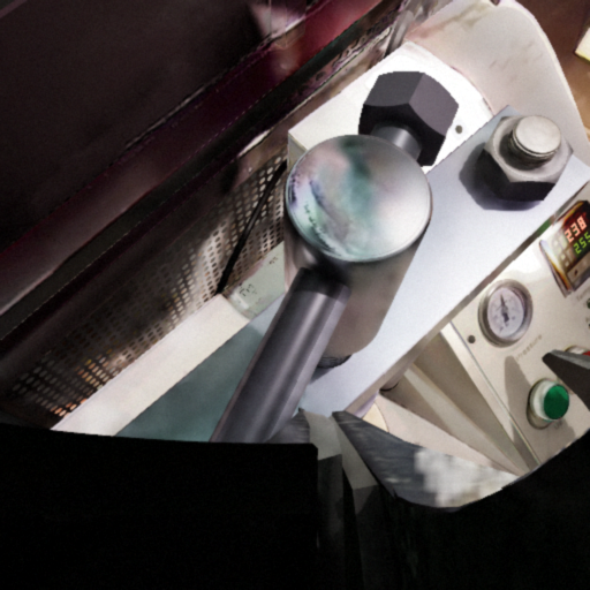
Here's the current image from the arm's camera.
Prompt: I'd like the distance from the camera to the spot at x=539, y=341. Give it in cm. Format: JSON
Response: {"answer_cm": 42.3}

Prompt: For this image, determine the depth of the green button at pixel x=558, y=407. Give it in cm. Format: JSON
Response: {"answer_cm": 41.8}

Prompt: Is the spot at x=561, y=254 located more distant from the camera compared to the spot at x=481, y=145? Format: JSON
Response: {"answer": true}

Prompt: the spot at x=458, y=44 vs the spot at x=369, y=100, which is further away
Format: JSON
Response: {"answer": "spot at x=458, y=44"}

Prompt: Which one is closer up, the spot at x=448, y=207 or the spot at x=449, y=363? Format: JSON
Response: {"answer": "spot at x=448, y=207"}

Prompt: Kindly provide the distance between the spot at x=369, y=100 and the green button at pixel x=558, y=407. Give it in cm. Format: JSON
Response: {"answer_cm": 37.1}

